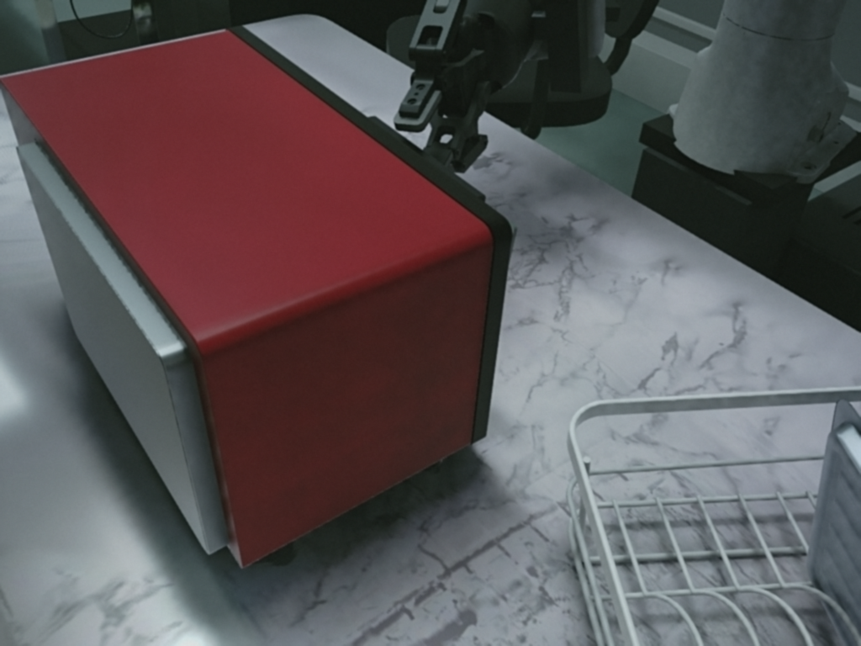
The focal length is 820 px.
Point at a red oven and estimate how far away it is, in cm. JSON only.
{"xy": [249, 299], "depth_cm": 37.9}
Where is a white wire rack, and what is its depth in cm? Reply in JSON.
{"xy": [685, 405], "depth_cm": 47.8}
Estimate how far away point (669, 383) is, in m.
0.629
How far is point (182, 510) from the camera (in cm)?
48.3
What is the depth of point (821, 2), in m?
0.752
